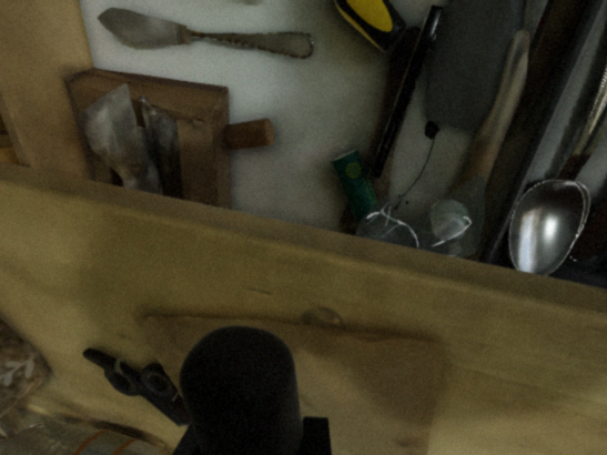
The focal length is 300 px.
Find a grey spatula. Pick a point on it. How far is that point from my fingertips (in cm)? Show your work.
Where the fingertips would meet: at (262, 449), depth ≈ 8.0 cm
Grey spatula: at (476, 58), depth ≈ 23.1 cm
Forward = object depth − fingertip depth = 23.1 − 8.0 = 15.1 cm
Right of the fingertips ≈ 14.0 cm
Down from the fingertips ≈ -20.7 cm
Distance = √(forward² + right² + down²) = √(15.1² + 14.0² + (-20.7)²) = 29.2 cm
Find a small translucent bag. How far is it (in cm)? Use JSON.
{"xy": [122, 134], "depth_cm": 27.1}
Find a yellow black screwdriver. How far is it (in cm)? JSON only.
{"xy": [366, 16], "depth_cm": 21.7}
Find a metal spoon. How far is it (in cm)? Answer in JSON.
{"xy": [543, 206], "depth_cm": 25.9}
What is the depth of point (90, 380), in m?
0.247
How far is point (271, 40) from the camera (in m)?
0.259
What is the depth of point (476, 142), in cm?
25.4
